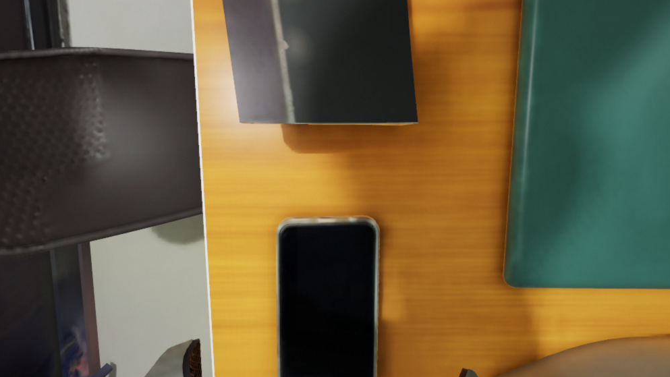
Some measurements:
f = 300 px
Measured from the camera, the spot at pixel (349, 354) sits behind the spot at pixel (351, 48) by 7.2 cm.
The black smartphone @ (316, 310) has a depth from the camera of 23.0 cm.
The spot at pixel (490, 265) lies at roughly 24.2 cm from the camera.
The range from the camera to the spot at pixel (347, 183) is 23.5 cm.
